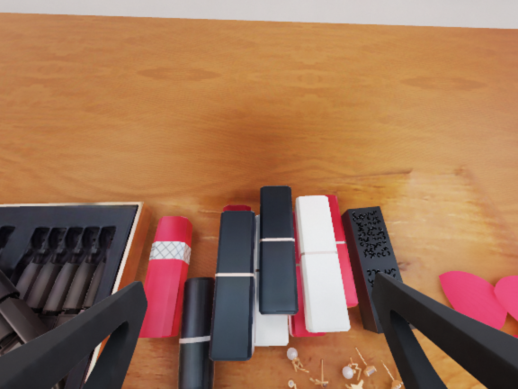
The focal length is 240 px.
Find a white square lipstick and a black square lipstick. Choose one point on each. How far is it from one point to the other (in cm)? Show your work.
White square lipstick: at (325, 275), depth ~ 12.9 cm
Black square lipstick: at (232, 236), depth ~ 13.6 cm
Offset in the image plane ~ 5.5 cm
Depth offset = 13.6 - 12.9 = 0.7 cm
Distance = sqrt(offset in the image plane**2 + depth offset**2) = sqrt(5.5**2 + 0.7**2) = 5.5 cm
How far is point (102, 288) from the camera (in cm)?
14.8
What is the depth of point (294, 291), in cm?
12.6
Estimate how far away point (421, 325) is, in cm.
7.6
